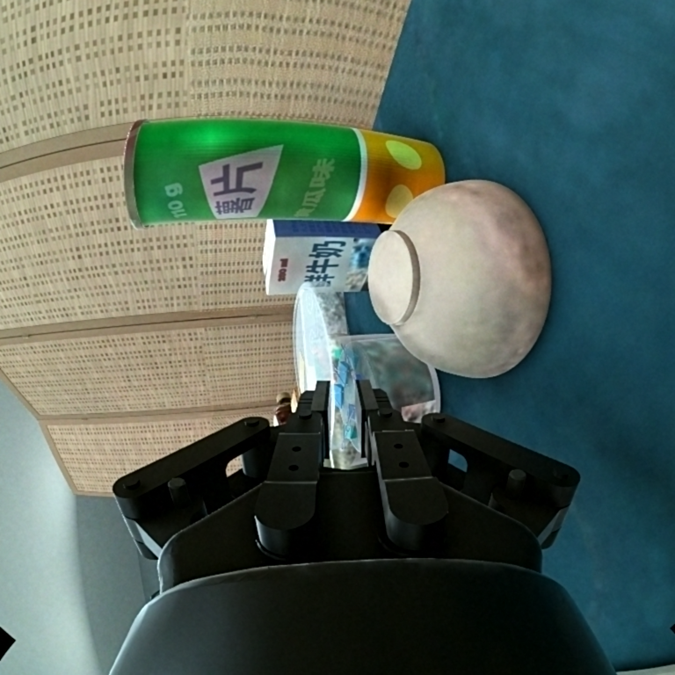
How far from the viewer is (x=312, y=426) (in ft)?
0.357

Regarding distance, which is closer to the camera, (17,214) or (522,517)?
(522,517)

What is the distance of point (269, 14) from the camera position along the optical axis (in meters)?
0.301

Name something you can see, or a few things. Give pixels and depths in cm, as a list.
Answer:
- green canister (184, 167): 14.8 cm

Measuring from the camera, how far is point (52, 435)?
0.896 m

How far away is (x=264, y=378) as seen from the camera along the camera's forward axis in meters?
1.021

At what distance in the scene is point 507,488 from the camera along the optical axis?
0.250 ft

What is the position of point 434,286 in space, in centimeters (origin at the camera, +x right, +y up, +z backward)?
(4.4, 2.3, -14.5)

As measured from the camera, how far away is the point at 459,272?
13.8cm

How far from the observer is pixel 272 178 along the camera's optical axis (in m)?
0.168

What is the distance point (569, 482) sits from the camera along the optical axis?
67 millimetres

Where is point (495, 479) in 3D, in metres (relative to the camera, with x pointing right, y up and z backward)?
(0.046, -0.041, -0.084)

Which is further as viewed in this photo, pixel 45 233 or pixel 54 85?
pixel 45 233

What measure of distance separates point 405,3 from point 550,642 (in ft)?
1.961

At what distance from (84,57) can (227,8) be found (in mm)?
218

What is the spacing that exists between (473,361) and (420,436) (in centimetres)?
6.5

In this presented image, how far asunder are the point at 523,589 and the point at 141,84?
1.958 ft

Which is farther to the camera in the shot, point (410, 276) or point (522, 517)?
point (410, 276)
